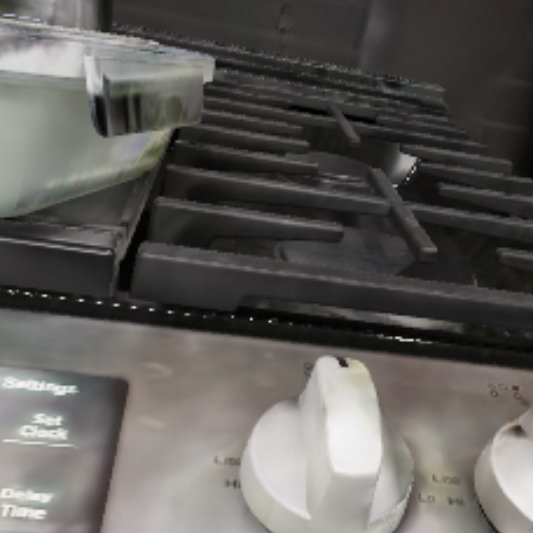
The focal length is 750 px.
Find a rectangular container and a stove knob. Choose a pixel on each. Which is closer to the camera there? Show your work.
Rectangular container: pixel (57, 113), depth ≈ 25.4 cm
Stove knob: pixel (312, 496), depth ≈ 20.2 cm
Comparison: 20.2 < 25.4
Closer: stove knob
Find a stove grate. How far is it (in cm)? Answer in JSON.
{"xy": [239, 108], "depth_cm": 59.4}
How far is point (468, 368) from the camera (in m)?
0.29
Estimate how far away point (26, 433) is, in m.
0.22
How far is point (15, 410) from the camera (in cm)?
22.6
